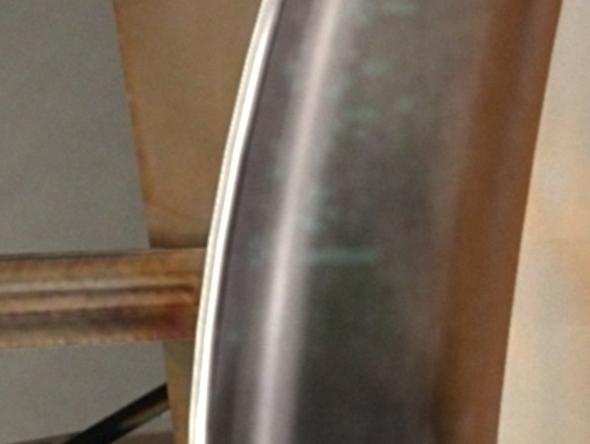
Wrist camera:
### how far away is pixel 337,145 from the camera in this shot
Use mm.
114 mm

### which one closer to camera, pixel 180,423 or the silver kitchen cleaver near 380,2?
the silver kitchen cleaver near 380,2

### Depth estimate for pixel 582,391, please. Use mm.
304 mm

### Can you tell if pixel 57,320 is closer to the camera than pixel 144,405?
yes

### the depth at pixel 135,120 (mm)?
459 mm

### Checking: how far is pixel 147,179 from my camera right now (mm)?
460 mm

